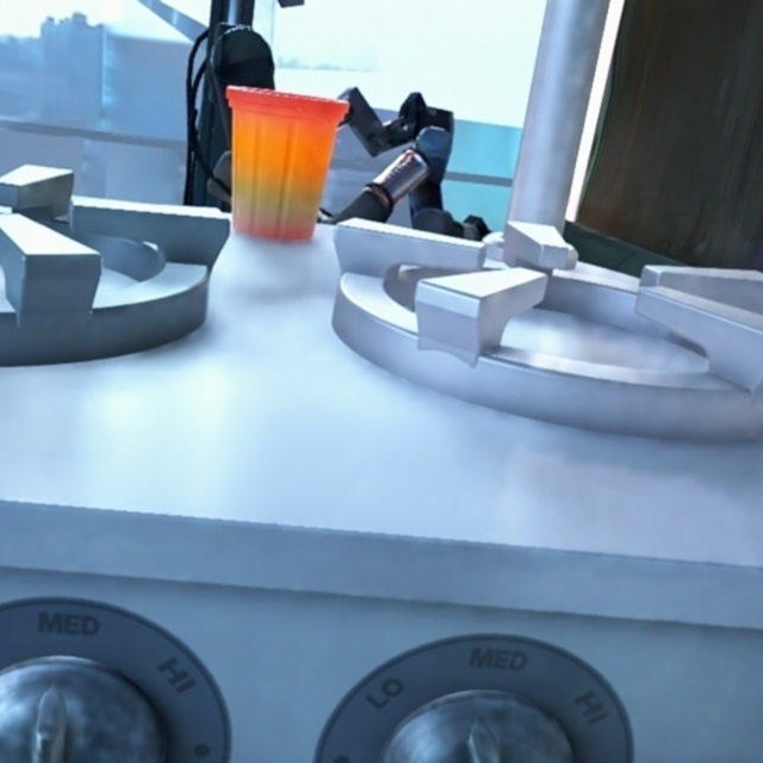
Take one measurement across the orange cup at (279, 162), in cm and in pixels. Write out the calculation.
Physical span ≈ 5.8 cm
Edge pixels: (270, 238), (288, 93)
Apparent span = √((288 − 270)² + (238 − 93)²) = 146 px
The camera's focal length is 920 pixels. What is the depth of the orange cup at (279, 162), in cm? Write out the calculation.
Distance = focal length × physical span ÷ apparent span = 920 × 5.8 ÷ 146 = 36.5 cm
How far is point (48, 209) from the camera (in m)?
0.302
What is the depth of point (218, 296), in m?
0.283
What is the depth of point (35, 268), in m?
0.194
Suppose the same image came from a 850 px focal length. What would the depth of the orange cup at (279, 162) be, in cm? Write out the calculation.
Distance = focal length × physical span ÷ apparent span = 850 × 5.8 ÷ 146 = 33.8 cm
